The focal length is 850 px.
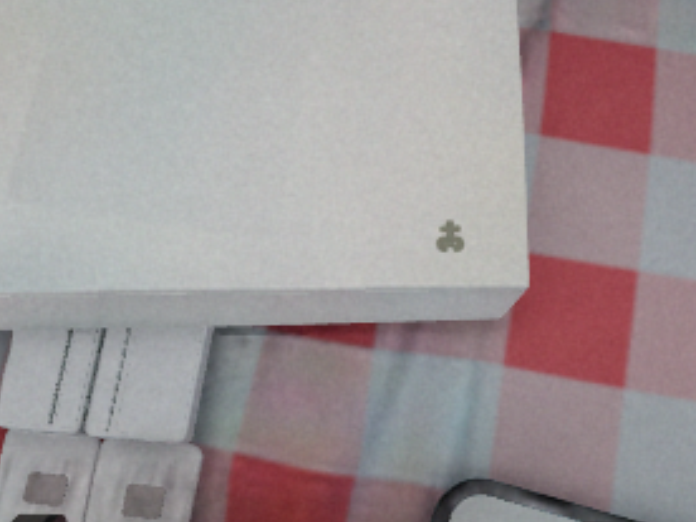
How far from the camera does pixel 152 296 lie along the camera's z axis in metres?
0.228

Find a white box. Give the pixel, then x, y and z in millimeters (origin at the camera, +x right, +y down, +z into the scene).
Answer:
(76, 44), at (-75, -60, 241)

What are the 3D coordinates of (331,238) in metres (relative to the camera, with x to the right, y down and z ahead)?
(-0.004, -0.006, 0.226)

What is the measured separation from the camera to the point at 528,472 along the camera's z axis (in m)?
0.268

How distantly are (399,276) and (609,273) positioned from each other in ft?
0.319

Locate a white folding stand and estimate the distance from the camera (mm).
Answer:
(147, 437), 257 mm

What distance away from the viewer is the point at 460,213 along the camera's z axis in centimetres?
22.9

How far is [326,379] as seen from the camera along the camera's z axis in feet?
0.904

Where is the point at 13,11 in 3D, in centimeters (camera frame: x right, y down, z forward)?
(-9.4, -7.0, 24.4)

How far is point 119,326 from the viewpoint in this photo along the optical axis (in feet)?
0.858

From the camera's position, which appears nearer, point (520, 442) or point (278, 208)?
point (278, 208)

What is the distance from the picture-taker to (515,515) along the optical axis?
0.260 metres

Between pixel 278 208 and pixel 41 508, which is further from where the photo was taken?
pixel 41 508

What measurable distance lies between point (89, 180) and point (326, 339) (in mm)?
92

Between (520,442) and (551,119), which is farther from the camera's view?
(551,119)

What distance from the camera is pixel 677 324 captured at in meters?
0.282

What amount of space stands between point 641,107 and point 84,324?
0.663 feet

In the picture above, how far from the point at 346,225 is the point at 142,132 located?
61 millimetres

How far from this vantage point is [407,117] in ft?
0.776
